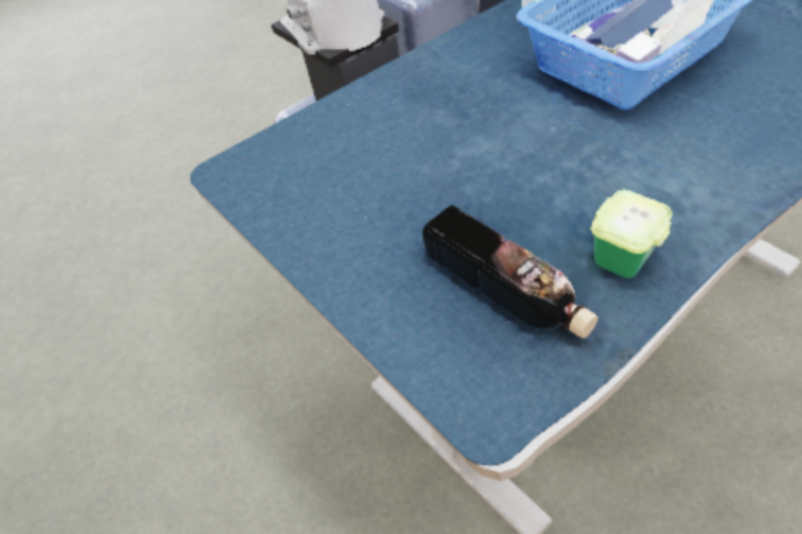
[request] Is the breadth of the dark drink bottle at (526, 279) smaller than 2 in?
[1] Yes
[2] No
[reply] [2] No
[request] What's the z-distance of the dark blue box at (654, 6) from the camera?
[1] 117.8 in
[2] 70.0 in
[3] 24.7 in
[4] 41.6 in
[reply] [4] 41.6 in
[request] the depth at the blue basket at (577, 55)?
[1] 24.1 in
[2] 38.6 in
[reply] [2] 38.6 in
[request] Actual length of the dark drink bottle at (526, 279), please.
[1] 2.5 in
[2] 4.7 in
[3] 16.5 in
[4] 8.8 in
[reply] [4] 8.8 in
